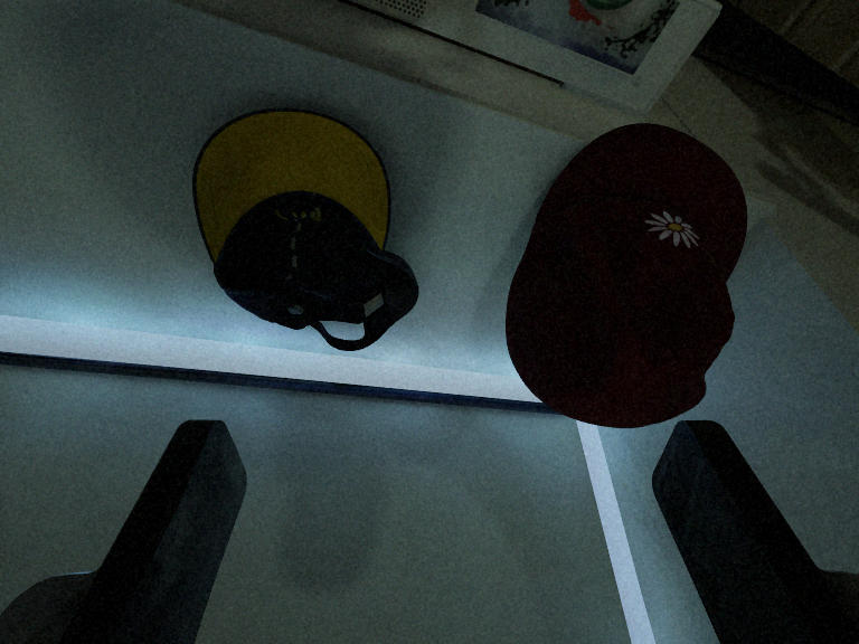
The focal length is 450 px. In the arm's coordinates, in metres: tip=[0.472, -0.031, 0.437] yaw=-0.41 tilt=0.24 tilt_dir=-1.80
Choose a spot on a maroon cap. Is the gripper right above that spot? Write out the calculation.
Maroon cap: at (564, 291)
Spot straight below the gripper: above the image
Offset right in the image ≈ 0.116 m
Offset up in the image ≈ -0.179 m
Image right, in the arm's axes = (cos(yaw), sin(yaw)) = (cos(-0.41), sin(-0.41)) = (0.917, -0.399)
Image up, in the arm's axes = (-sin(yaw), cos(yaw)) = (0.399, 0.917)
Move = offset right × image right + offset up × image up = 0.116 × (0.917, -0.399) + (-0.179) × (0.399, 0.917) = (0.035, -0.210) m
Target = tip + move = (0.472, -0.031) + (0.035, -0.210) = (0.507, -0.241) m
Distance to move = √(0.035² + (-0.210)²) = 0.213 m
Lined up (within 0.02 m)? 0.213 ≥ 0.02, so no
